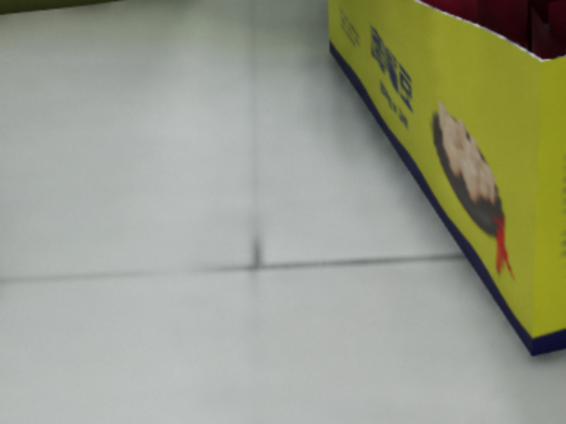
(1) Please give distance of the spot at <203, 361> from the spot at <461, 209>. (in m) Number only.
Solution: 0.144
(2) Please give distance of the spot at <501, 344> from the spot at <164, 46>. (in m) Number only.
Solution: 0.346
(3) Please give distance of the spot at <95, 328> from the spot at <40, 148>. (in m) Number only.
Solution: 0.173
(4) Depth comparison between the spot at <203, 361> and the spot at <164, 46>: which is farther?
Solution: spot at <164, 46>
